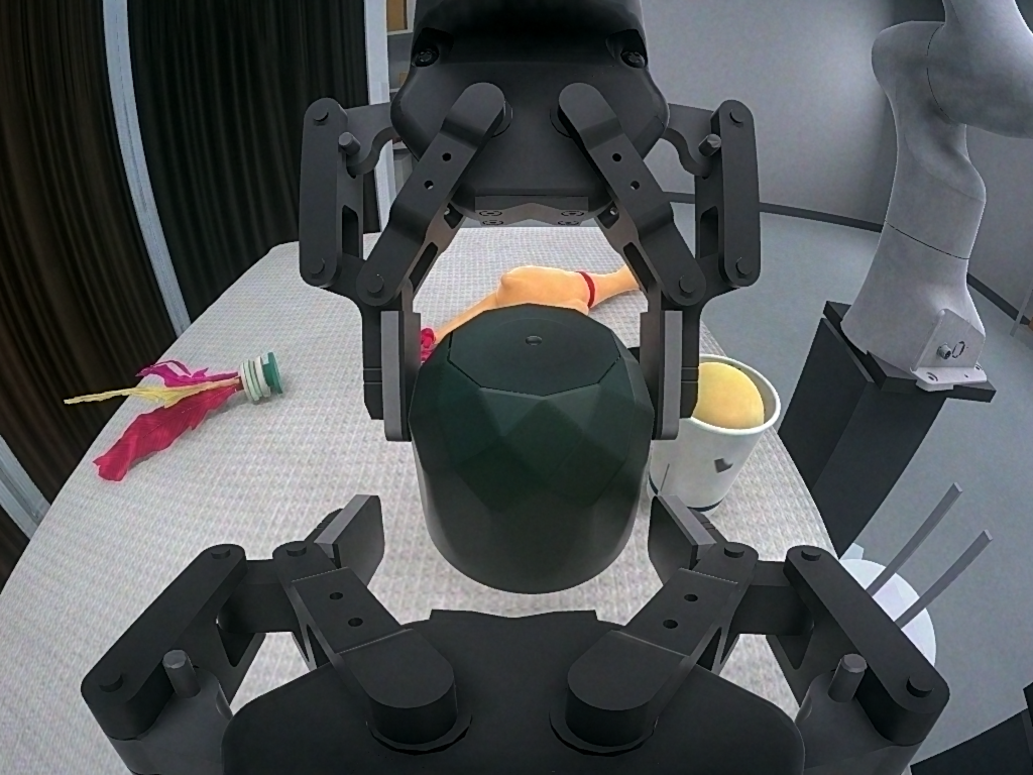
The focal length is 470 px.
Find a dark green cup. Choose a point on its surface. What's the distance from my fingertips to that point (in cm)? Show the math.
Where the fingertips would meet: at (516, 519), depth ~ 14.7 cm
Dark green cup: at (525, 466), depth ~ 10.6 cm
Ahead = object depth - fingertip depth = 10.6 - 14.7 = -4.1 cm
Right of the fingertips ~ 0.2 cm
Down from the fingertips ~ -2.4 cm
Straight-line distance = sqrt(ahead**2 + right**2 + down**2) = sqrt((-4.1)**2 + 0.2**2 + (-2.4)**2) = 4.8 cm
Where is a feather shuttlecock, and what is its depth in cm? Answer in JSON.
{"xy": [154, 428], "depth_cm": 32.0}
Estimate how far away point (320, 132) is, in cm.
11.6
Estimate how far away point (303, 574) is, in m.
0.086
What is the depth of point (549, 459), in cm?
10.6
